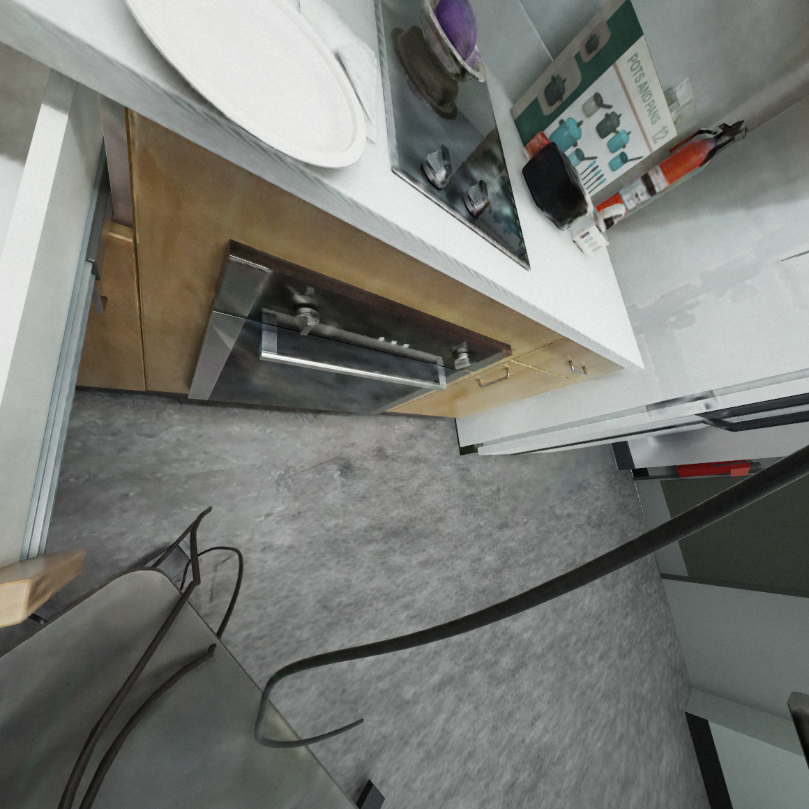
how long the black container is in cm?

21.3

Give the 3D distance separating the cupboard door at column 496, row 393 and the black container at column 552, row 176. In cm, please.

66.7

